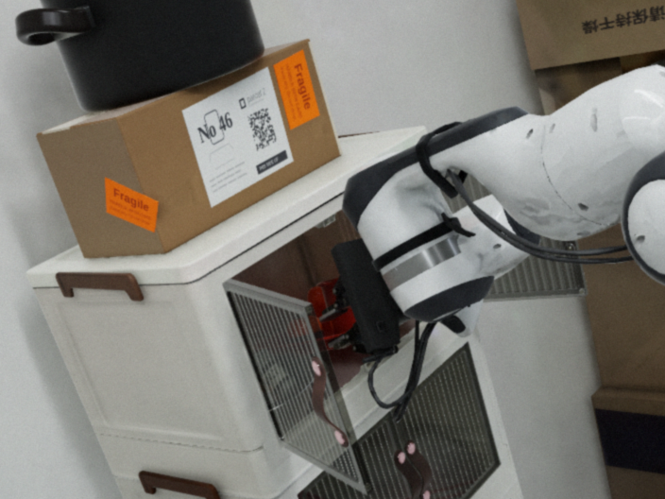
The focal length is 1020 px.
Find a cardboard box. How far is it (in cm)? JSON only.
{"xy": [120, 199], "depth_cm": 111.2}
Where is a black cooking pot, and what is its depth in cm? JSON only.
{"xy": [115, 17], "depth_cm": 108.4}
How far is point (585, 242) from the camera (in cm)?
212.2
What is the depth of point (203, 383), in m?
1.113
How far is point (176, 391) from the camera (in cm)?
115.5
